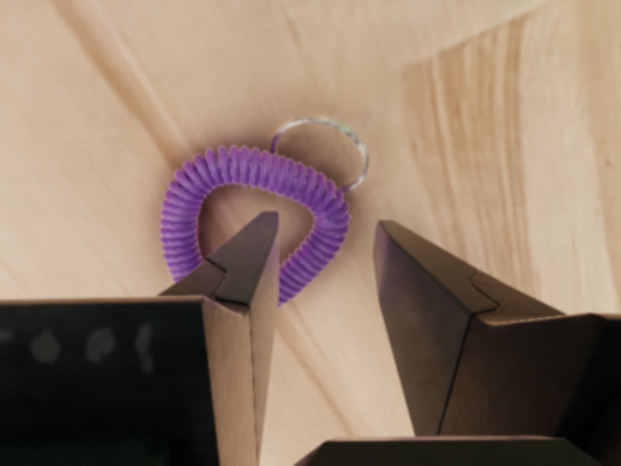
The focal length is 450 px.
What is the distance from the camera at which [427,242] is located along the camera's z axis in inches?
3.77

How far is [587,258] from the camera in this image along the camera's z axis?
0.14 meters

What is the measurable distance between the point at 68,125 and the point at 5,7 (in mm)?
27

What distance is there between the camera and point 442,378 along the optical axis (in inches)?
2.95

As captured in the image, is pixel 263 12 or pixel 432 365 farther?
pixel 263 12

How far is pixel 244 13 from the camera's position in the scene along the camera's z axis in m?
0.10

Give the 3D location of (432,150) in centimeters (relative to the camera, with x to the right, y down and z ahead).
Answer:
(3.2, -2.2, 11.9)

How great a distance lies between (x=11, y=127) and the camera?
111mm

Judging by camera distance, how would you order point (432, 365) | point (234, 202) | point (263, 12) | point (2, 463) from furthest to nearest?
point (234, 202)
point (263, 12)
point (432, 365)
point (2, 463)

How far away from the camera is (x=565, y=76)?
11.1cm

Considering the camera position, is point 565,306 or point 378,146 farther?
point 565,306

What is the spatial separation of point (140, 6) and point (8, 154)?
0.168 ft

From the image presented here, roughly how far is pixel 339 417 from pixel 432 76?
12.2 cm

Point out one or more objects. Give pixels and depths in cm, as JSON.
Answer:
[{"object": "purple spring keychain", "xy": [327, 211], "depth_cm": 11.4}]

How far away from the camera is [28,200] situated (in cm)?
12.0

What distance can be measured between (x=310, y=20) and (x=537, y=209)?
0.08m

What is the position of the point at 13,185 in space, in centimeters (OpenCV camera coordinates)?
(-7.8, -1.2, 11.8)

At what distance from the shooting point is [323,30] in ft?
0.34
